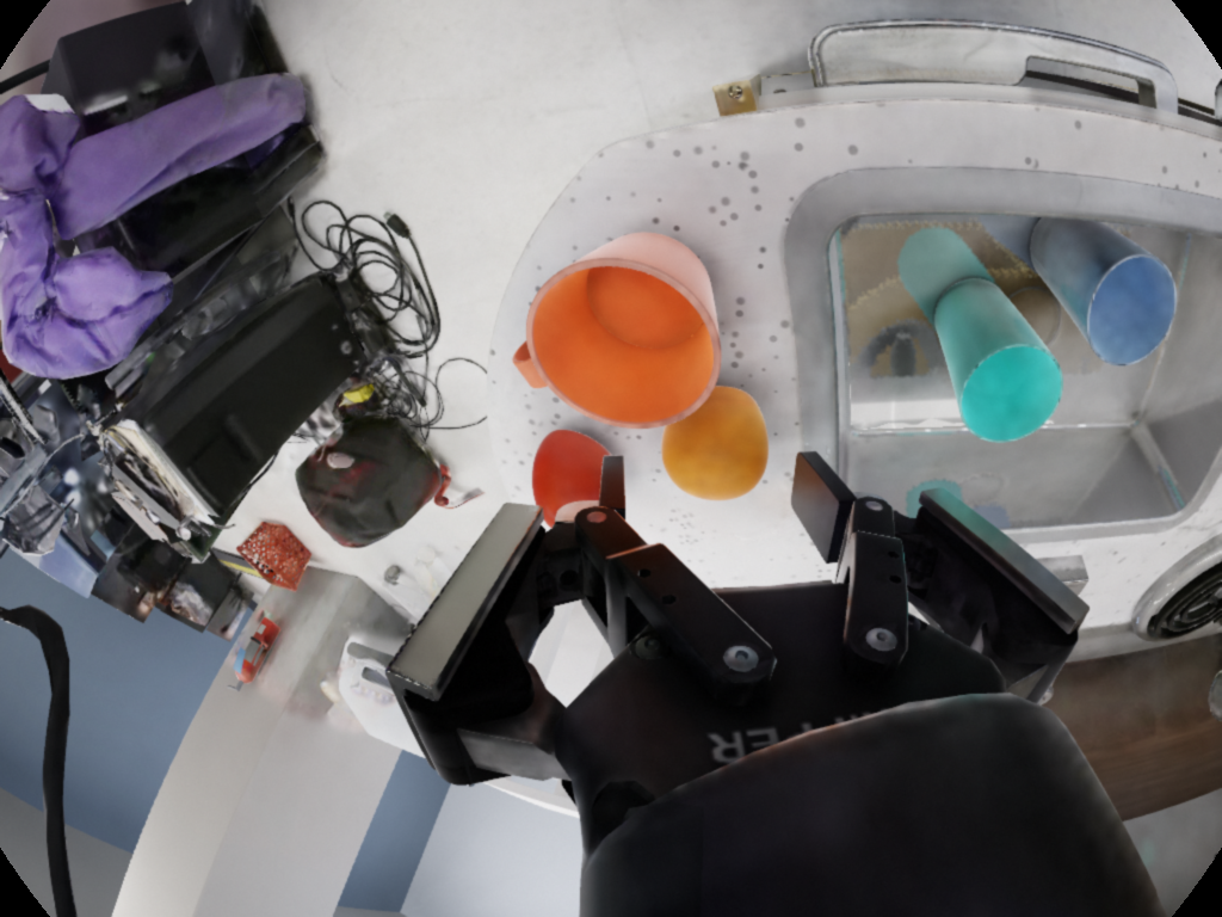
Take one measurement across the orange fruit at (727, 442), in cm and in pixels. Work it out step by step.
Actual size ≈ 4.1 cm
Edge pixels: (675, 483), (762, 415)
Apparent size = √((762 - 675)² + (483 - 415)²) = 110 px
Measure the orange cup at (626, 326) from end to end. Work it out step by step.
Actual size ≈ 5.5 cm
Edge pixels: (535, 295), (721, 359)
Apparent size = √((721 - 535)² + (359 - 295)²) = 197 px
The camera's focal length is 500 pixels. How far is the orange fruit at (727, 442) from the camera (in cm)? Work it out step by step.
Depth = focal length · actual size / apparent size = 500 · 4.1 / 110 = 18.6 cm
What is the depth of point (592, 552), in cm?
11.1
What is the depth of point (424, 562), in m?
1.62
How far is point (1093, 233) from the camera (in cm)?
11.4
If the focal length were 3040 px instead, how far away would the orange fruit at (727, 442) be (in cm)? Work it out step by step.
Depth = focal length · actual size / apparent size = 3040 · 4.1 / 110 = 113.3 cm
